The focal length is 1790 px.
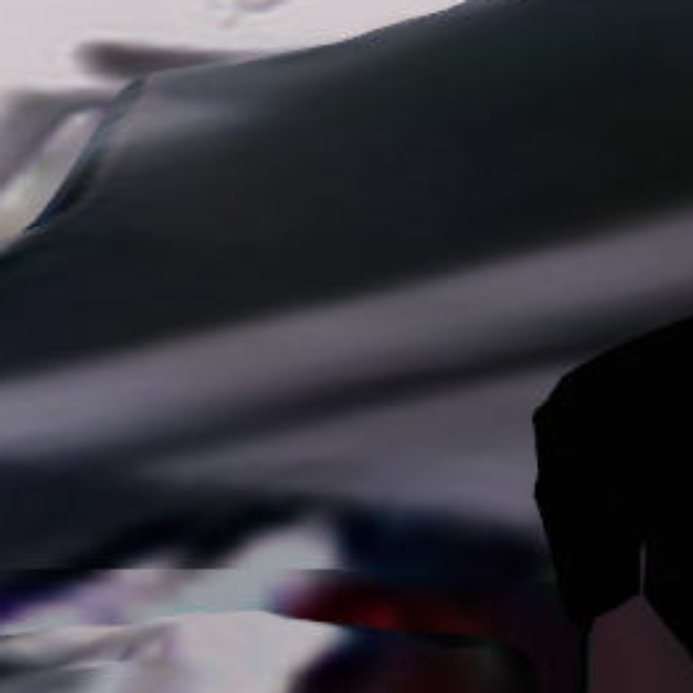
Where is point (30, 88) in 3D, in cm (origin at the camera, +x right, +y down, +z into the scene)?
(-10.8, -8.8, 61.0)

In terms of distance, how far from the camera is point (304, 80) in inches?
21.81

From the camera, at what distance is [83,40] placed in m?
0.633

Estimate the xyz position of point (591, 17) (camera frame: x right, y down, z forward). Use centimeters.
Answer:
(7.1, -9.6, 53.8)

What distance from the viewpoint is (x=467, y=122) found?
1.701 ft

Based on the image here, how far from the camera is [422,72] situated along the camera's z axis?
540 millimetres

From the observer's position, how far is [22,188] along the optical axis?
58.0 centimetres

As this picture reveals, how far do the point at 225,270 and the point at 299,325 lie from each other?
0.037m

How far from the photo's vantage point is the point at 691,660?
0.336 metres

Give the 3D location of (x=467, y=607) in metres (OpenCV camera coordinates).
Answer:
(0.026, 0.055, 0.381)

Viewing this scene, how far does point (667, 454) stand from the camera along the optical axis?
0.383 m

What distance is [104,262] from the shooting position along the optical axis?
46.7 cm

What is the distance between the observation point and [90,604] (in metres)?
0.386
